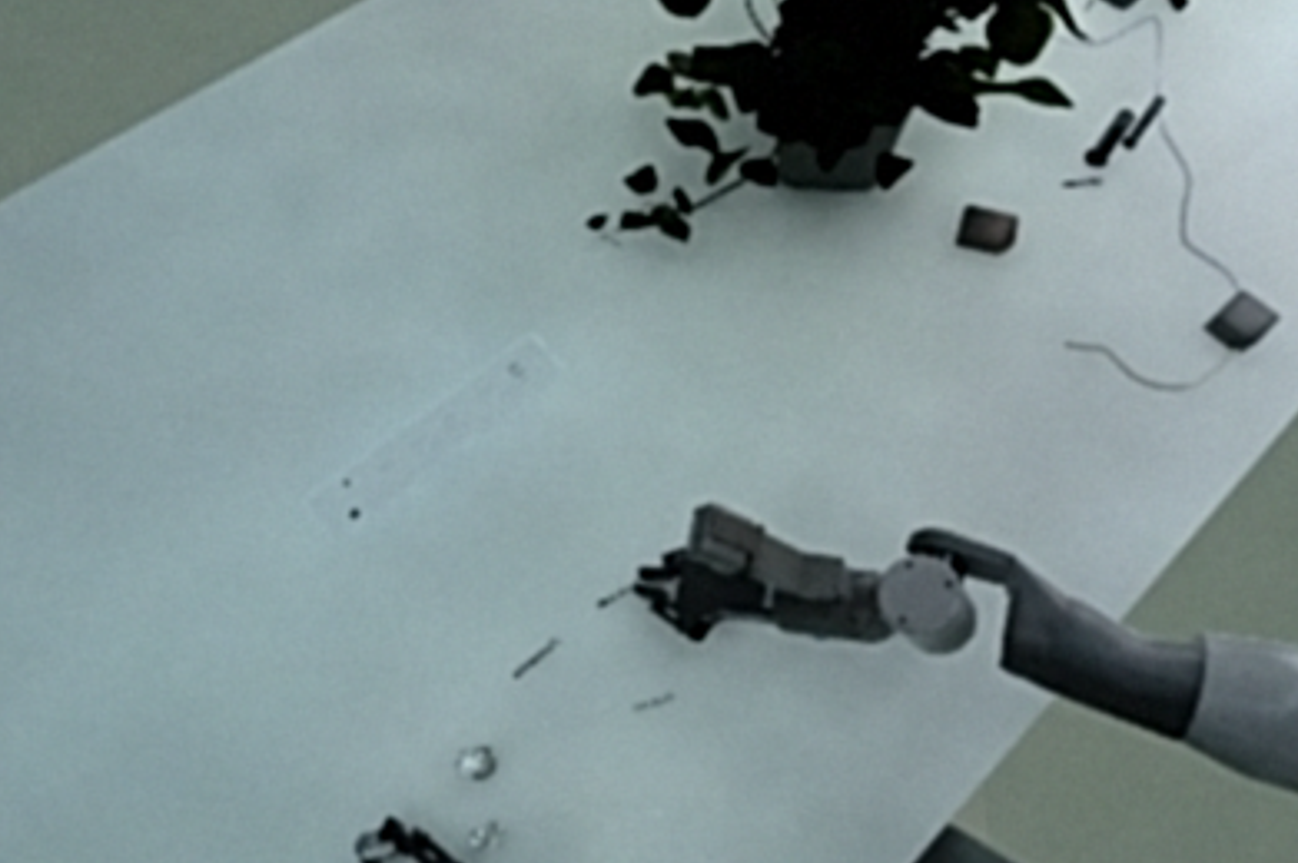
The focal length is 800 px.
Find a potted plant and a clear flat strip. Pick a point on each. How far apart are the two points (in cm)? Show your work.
Potted plant: pixel (814, 78), depth: about 73.4 cm
Clear flat strip: pixel (426, 429), depth: about 82.4 cm
Difference across the image: about 50.0 cm
Depth difference = 82.4 - 73.4 = 9.0 cm
Straight-line distance = sqrt(difference across the image^2 + depth difference^2) = sqrt(50.0^2 + 9.0^2) = 50.8 cm
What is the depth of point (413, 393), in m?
0.84
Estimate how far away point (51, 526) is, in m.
0.78
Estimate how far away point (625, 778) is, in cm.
70.2
